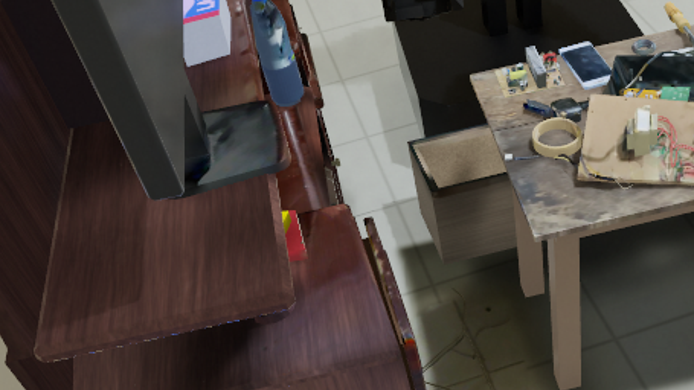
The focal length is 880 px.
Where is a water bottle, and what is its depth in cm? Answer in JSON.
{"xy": [263, 14], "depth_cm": 158.8}
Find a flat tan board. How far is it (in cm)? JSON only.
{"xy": [636, 157], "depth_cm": 146.1}
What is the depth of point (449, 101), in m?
2.151
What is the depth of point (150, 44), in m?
0.984
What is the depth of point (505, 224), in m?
2.062
